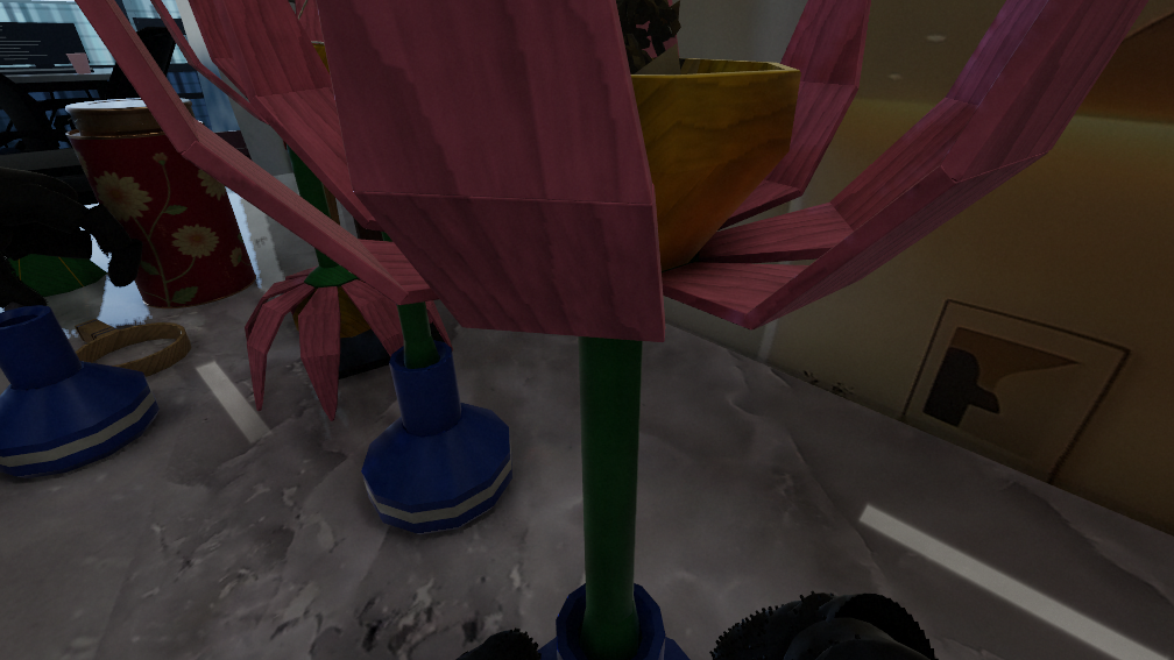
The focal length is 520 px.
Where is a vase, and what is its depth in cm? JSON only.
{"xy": [460, 475], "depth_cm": 28.7}
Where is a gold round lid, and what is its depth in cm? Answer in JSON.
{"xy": [80, 116], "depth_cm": 45.4}
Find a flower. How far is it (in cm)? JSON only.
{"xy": [506, 79], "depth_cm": 3.0}
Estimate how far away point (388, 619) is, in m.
0.251
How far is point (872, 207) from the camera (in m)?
0.086
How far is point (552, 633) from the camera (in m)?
0.246
